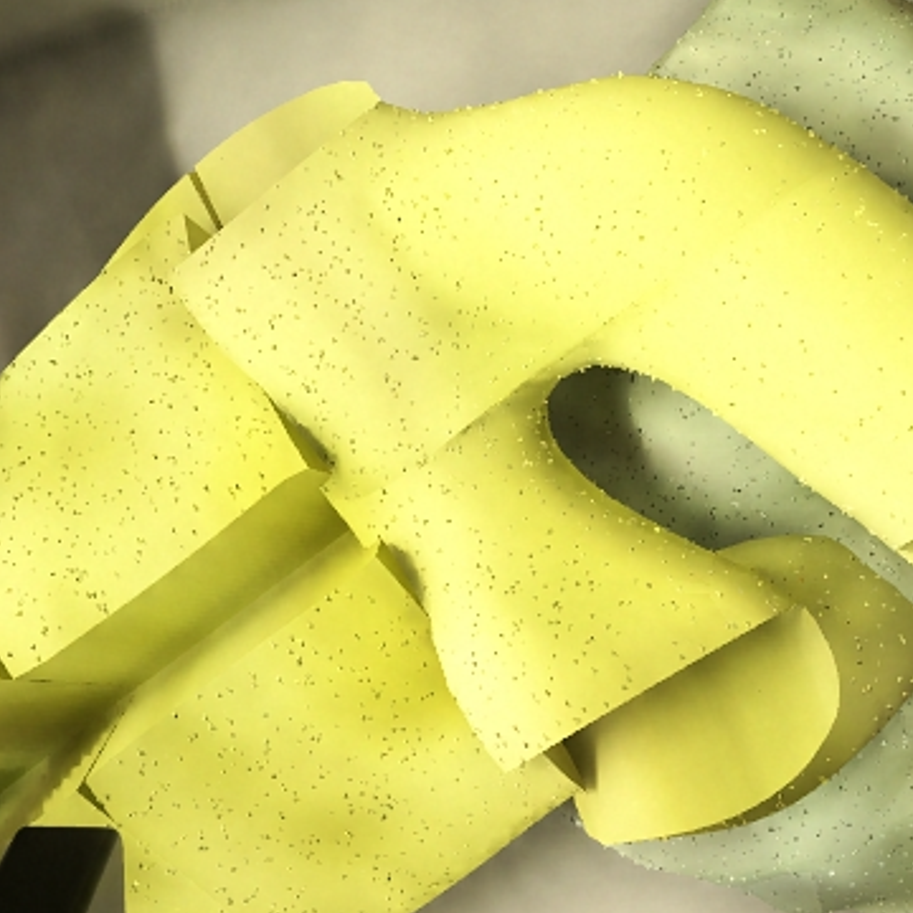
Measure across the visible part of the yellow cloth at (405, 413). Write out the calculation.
Physical size ~ 16.3 cm
Edges: (215, 148), (707, 833)
Size in the image = sqrt((707 - 215)**2 + (833 - 148)**2) = 843 px
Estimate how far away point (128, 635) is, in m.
0.293
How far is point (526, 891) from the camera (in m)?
0.353
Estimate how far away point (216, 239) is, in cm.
27.9
